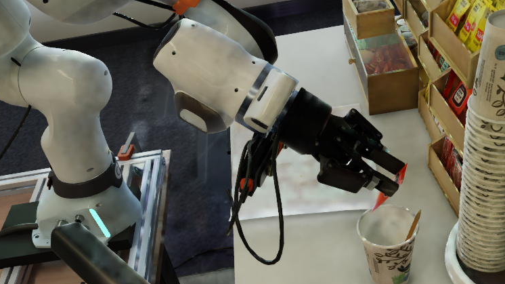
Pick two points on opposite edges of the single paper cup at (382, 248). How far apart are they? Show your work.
True size ≈ 7.6 cm
Edge pixels: (365, 254), (414, 239)
Size in the image = sqrt((414 - 365)^2 + (254 - 239)^2) = 51 px
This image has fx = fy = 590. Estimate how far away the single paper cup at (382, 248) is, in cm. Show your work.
Distance from the camera = focal length * true size / size in the image = 590 * 7.6 / 51 = 87.9 cm
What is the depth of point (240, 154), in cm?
121.5
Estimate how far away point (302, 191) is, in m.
1.099
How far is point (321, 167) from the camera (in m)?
0.738
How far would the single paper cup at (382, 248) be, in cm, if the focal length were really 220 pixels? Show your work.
Distance from the camera = focal length * true size / size in the image = 220 * 7.6 / 51 = 32.8 cm
